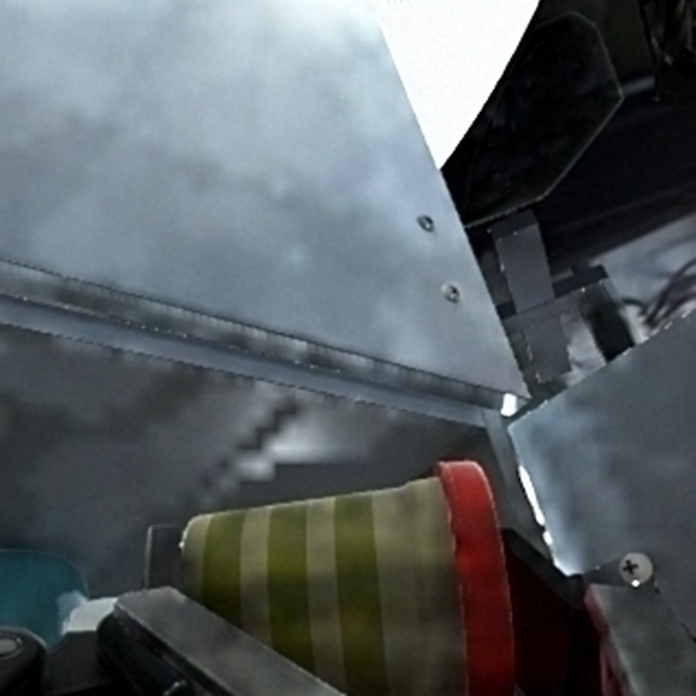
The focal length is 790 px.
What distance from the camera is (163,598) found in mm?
105

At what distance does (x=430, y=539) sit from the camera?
13.4cm

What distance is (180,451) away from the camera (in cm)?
22.4

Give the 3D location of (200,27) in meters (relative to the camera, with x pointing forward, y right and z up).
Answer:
(0.269, -0.052, 0.104)

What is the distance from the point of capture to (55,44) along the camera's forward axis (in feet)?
0.702

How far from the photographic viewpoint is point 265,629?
0.131m

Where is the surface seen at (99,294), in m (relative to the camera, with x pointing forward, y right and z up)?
(0.172, -0.057, 0.012)

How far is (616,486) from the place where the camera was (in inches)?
9.01

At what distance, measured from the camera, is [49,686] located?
9.5 centimetres

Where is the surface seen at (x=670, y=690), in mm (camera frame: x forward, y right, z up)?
(89, 34, -37)

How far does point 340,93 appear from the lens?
0.302 meters

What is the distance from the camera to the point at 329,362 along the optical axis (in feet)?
0.701
